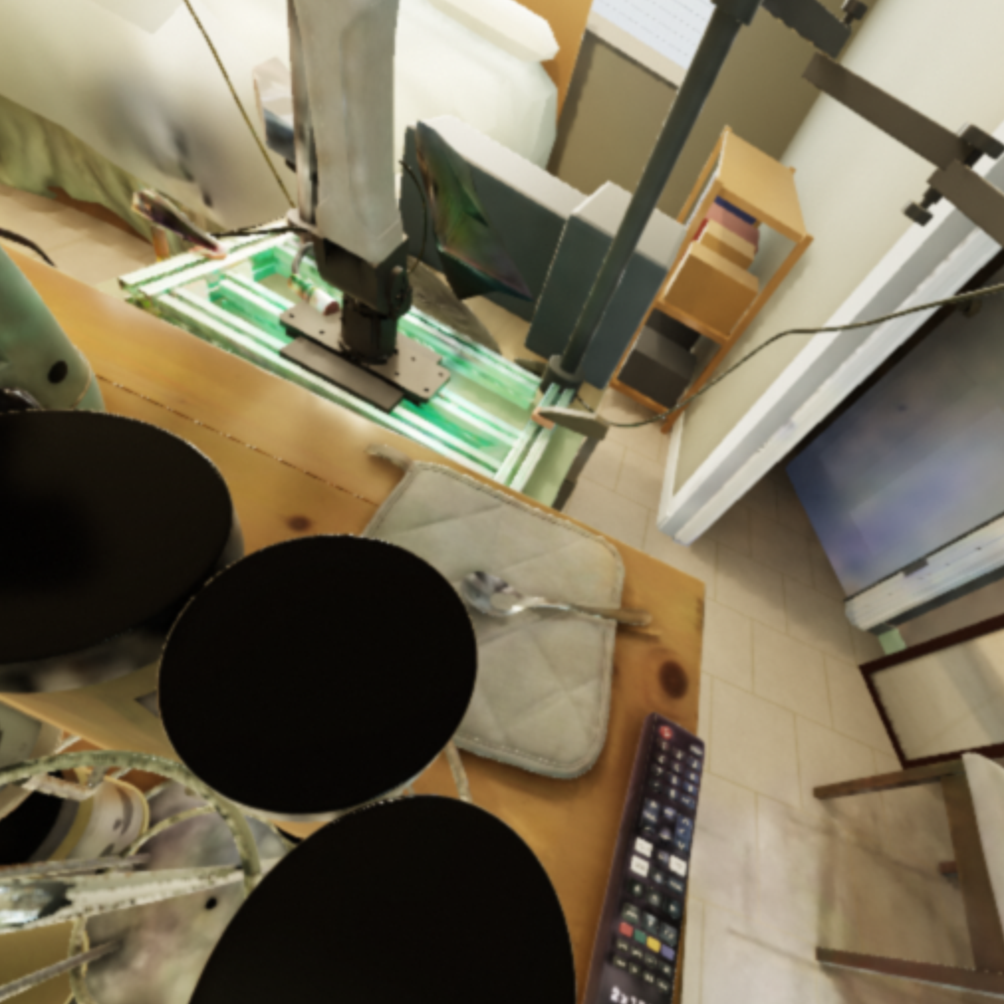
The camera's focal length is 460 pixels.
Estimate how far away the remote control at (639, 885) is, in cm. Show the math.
Real span ≈ 4.6 cm
Edges: (607, 880), (686, 894)
Apparent span = √((686 - 607)² + (894 - 880)²) = 80 px
Depth = focal length × real span / apparent span = 460 × 4.6 / 80 = 26.4 cm
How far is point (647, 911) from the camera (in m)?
0.260
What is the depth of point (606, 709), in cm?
33.3
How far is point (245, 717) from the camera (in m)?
0.063
